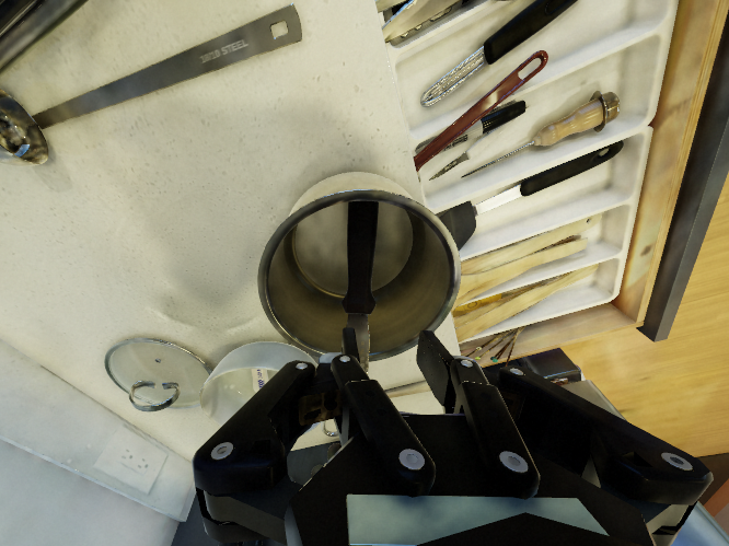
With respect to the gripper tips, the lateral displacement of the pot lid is 304 millimetres to the left.
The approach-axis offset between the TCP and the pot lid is 232 millimetres.
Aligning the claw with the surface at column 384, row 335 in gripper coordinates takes 25 millimetres to the right and 52 millimetres down.
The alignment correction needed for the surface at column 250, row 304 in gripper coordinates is 143 millimetres to the left and 43 millimetres down.
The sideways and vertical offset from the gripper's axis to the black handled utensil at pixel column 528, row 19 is 182 millimetres to the right and 274 millimetres up.
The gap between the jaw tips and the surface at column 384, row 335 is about 141 millimetres.
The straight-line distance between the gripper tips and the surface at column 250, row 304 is 260 millimetres.
